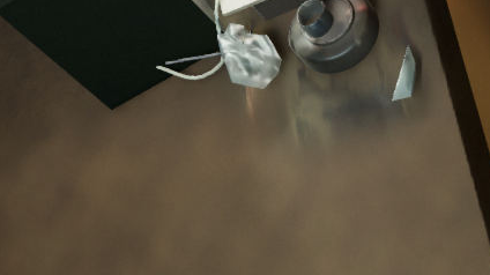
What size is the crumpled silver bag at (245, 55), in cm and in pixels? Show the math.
Actual span ≈ 12.6 cm
Edges: (219, 49), (280, 64)
Apparent span = √((280 - 219)² + (64 - 49)²) = 63 px
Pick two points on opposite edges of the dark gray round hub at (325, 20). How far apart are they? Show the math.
Actual span ≈ 15.8 cm
Edges: (305, 0), (363, 58)
Apparent span = √((363 - 305)² + (58 - 0)²) = 82 px
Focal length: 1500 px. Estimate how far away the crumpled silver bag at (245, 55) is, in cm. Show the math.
Depth = focal length · actual span / apparent span = 1500 · 12.6 / 63 = 300.0 cm
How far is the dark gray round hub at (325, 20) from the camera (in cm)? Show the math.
Depth = focal length · actual span / apparent span = 1500 · 15.8 / 82 = 289.0 cm
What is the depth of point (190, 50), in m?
3.030
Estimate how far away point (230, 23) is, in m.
3.021
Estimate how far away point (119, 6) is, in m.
2.876
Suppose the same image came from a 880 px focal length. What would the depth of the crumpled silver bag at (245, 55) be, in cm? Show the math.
Depth = focal length · actual span / apparent span = 880 · 12.6 / 63 = 176.0 cm
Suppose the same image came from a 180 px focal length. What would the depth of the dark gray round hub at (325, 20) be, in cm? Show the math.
Depth = focal length · actual span / apparent span = 180 · 15.8 / 82 = 34.7 cm
